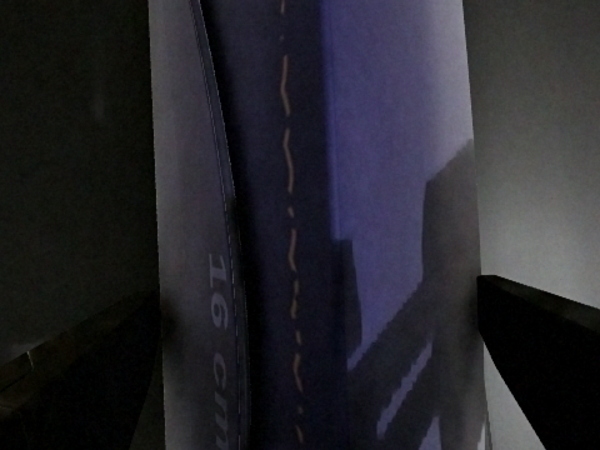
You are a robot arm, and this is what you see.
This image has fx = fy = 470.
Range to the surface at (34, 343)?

Its depth is about 0.142 m.

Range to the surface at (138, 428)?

Its depth is about 0.146 m.

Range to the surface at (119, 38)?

Its depth is about 0.141 m.

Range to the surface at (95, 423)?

Its depth is about 0.074 m.

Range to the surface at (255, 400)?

Its depth is about 0.073 m.

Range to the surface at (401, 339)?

Its depth is about 0.069 m.

